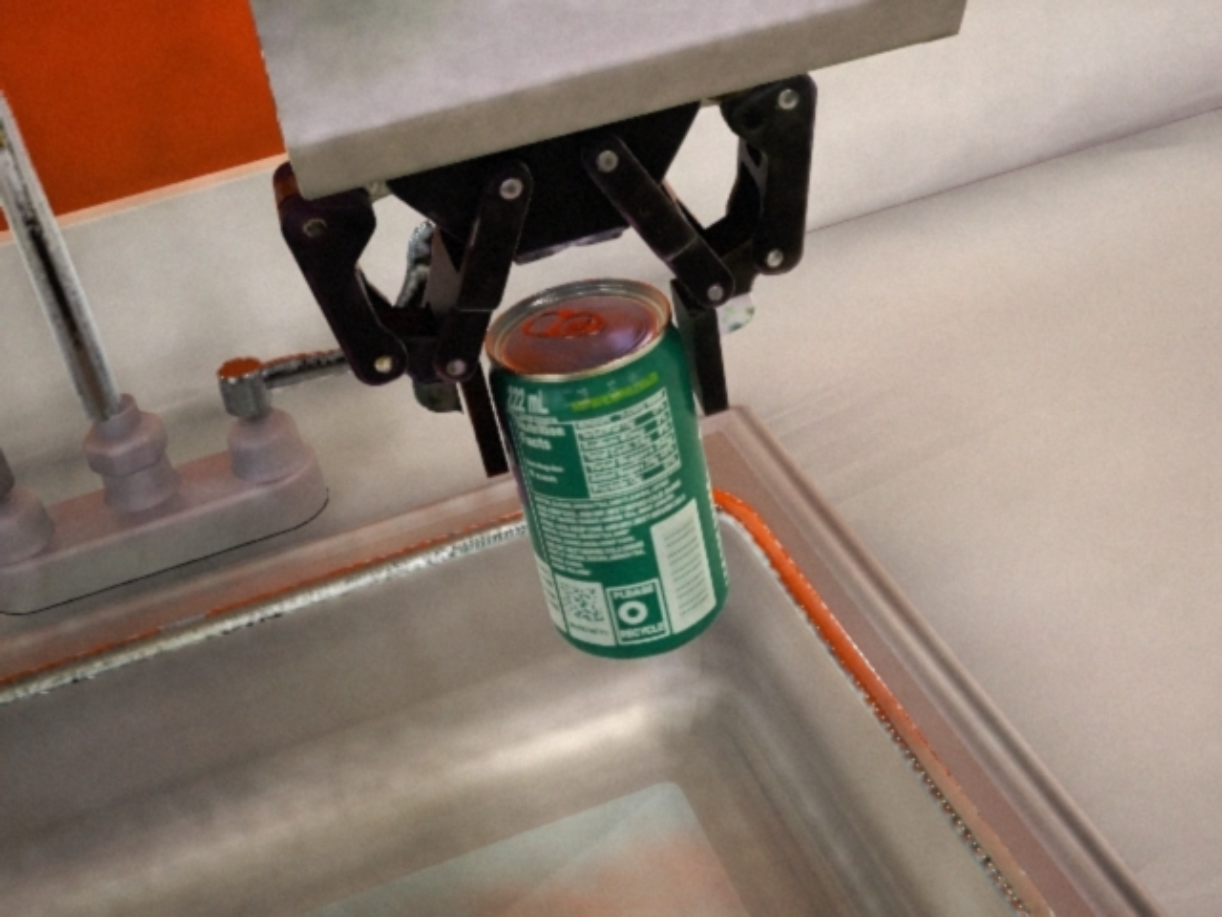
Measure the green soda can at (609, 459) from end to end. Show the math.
Actual span ≈ 11.3 cm
Endpoints: (565, 282), (658, 654)
Span in the image = √((658 − 565)² + (654 − 282)²) = 383 px
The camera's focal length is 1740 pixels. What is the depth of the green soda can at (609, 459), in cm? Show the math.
Distance from the camera = focal length × actual span / span in the image = 1740 × 11.3 / 383 = 51.3 cm
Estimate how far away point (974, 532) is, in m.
0.626
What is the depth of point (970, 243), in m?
0.803
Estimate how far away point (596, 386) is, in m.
0.470
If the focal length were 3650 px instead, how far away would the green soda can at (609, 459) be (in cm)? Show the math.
Distance from the camera = focal length × actual span / span in the image = 3650 × 11.3 / 383 = 107.7 cm
